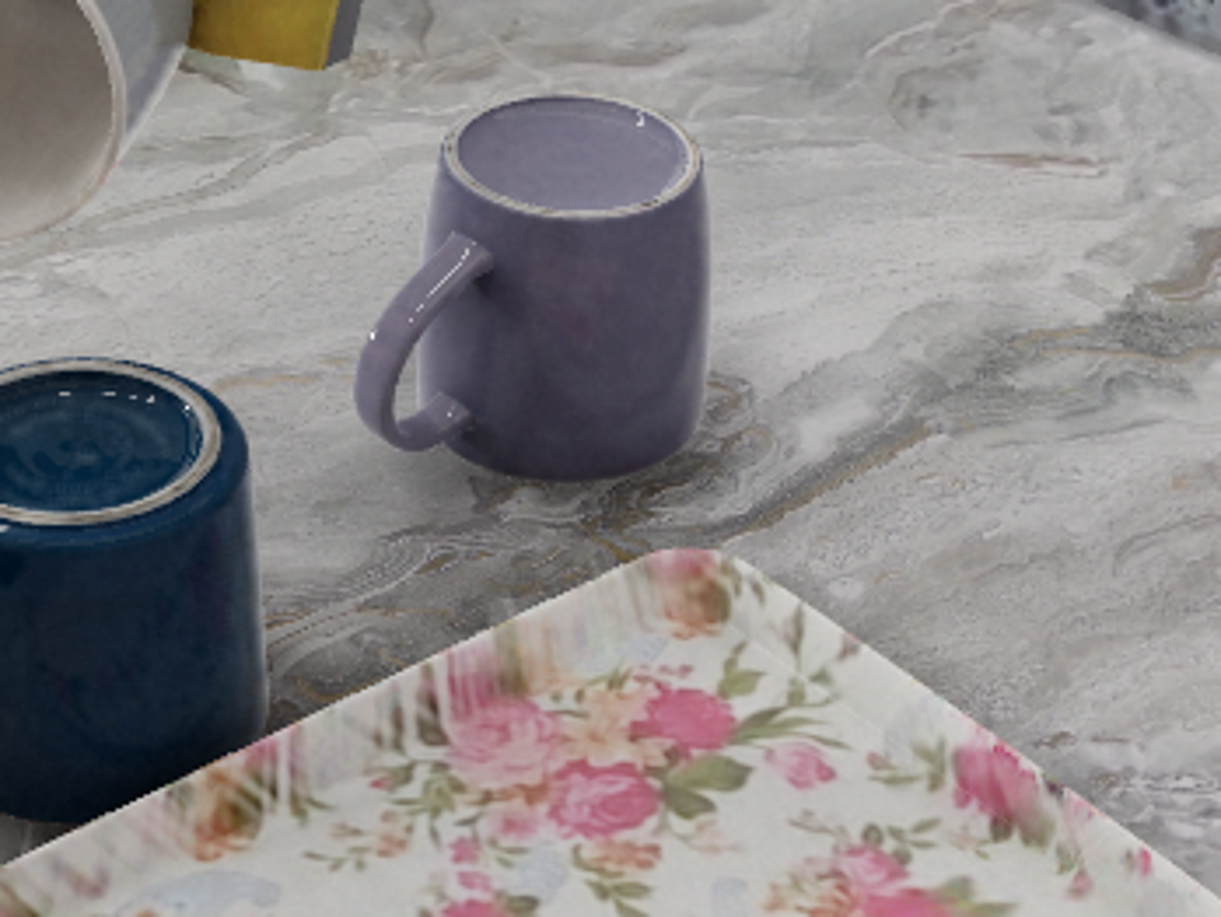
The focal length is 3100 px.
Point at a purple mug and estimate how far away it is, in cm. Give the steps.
Position in the image: (544, 386)
Edge pixels: (507, 479), (603, 94)
Size in pixels = √((603 - 507)² + (479 - 94)²) = 397 px
True size ≈ 11.7 cm
Distance = focal length · true size / size in pixels = 3100 · 11.7 / 397 = 91.4 cm
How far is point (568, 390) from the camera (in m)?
0.879
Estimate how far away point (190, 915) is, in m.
0.739
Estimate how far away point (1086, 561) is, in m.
0.892
